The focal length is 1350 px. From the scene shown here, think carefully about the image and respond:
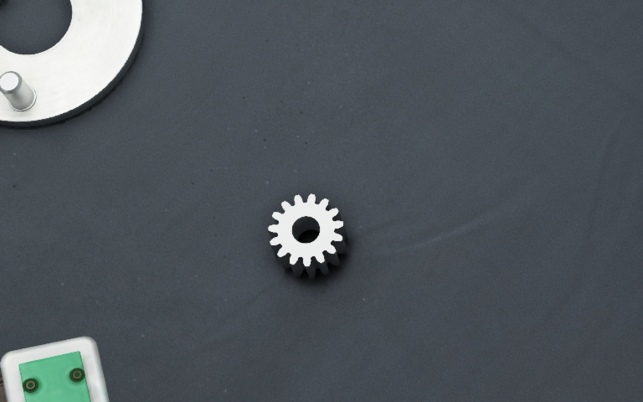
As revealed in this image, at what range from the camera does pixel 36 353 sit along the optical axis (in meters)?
0.577

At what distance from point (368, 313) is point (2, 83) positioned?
0.817ft

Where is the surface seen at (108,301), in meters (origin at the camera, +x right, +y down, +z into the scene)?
(-0.121, 0.057, 0.767)

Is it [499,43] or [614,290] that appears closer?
[614,290]

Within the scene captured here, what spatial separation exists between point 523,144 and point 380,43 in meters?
0.105

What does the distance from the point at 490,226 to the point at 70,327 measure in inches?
9.60

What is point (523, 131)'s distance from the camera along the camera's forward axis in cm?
77.4

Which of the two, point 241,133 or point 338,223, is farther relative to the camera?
point 241,133

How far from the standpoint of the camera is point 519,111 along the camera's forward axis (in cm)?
77.8

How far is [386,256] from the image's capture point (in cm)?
75.9

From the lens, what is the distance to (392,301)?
2.462ft

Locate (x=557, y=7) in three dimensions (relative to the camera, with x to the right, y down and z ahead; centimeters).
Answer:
(13.9, -11.4, 79.5)

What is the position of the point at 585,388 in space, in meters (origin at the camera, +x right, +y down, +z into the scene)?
(0.142, 0.101, 0.725)

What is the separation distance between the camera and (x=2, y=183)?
0.796 m

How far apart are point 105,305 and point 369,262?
152mm

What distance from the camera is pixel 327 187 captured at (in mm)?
775

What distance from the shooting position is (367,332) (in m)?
0.746

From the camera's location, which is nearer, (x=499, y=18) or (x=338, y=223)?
(x=338, y=223)

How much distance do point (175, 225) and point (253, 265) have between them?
52 millimetres

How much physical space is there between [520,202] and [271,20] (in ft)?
0.611

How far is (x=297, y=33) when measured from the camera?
2.647 ft
